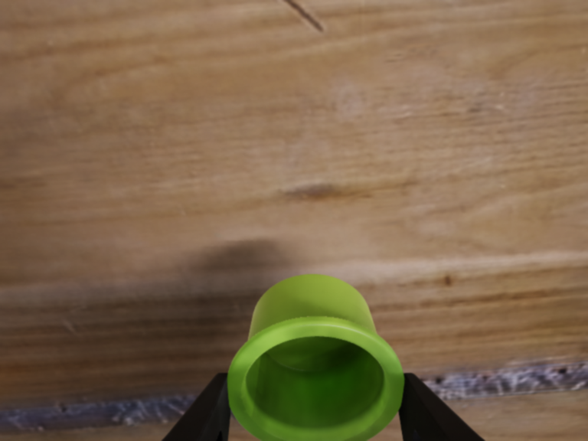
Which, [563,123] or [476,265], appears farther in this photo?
[476,265]

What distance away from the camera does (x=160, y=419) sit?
0.822 feet

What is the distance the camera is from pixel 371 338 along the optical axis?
0.113 metres

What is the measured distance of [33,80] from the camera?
169mm

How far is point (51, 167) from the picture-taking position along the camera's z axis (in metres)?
0.184

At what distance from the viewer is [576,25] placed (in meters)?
0.163

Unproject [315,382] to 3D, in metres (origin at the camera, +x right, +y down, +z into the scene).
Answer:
(0.007, 0.056, 0.150)

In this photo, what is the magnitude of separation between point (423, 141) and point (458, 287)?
0.078 m

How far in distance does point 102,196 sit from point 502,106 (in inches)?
6.81

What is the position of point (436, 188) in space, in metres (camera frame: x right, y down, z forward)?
(0.063, -0.014, 0.191)

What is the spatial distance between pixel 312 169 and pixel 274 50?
50mm

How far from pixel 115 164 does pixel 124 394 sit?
5.32 inches

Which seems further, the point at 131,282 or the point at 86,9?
the point at 131,282

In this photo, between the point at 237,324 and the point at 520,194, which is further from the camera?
the point at 237,324

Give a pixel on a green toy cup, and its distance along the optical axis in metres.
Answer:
(291,371), 0.153 metres

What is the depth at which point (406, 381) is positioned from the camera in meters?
0.117

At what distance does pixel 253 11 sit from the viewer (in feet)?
0.523

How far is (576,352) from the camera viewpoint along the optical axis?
0.762ft
